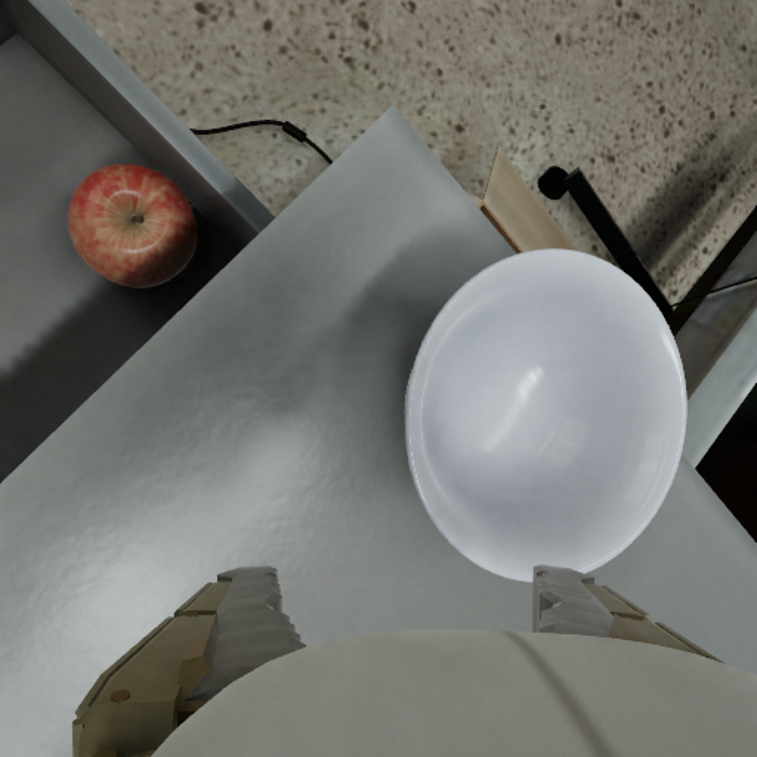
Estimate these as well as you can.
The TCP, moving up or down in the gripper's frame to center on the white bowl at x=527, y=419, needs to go 0.04 m up.
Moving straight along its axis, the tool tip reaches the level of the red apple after 0.20 m.
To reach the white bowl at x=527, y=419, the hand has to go right.
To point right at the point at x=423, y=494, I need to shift 0.01 m to the right and 0.02 m up.
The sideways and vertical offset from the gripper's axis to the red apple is 0.17 m to the left and 0.15 m up.
